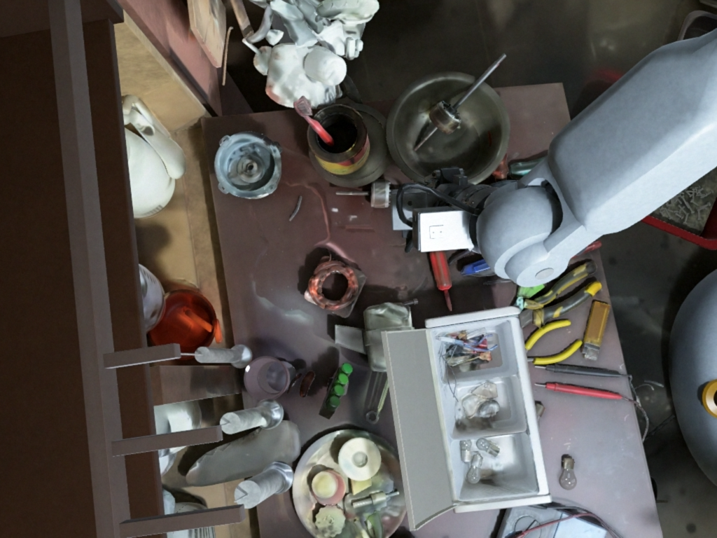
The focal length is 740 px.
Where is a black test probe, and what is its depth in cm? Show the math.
Position in the image: (575, 370)
Opposite edges: (536, 366), (620, 375)
Size in pixels = sqrt((620 - 536)**2 + (375 - 366)**2) = 84 px
Actual size ~ 12.3 cm
Depth = focal length * actual size / size in pixels = 740 * 12.3 / 84 = 108.4 cm
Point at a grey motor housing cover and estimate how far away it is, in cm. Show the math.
Position in the image: (248, 155)
Opposite edges: (246, 198), (249, 131)
Size in pixels = sqrt((249 - 246)**2 + (198 - 131)**2) = 67 px
Actual size ~ 10.3 cm
Depth = focal length * actual size / size in pixels = 740 * 10.3 / 67 = 113.8 cm
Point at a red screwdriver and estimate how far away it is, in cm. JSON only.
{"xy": [437, 265], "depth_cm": 111.9}
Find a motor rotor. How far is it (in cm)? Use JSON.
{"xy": [378, 198], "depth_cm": 112.2}
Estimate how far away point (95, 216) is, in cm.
75.3
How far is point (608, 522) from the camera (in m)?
1.078
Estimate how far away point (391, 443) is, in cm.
111.6
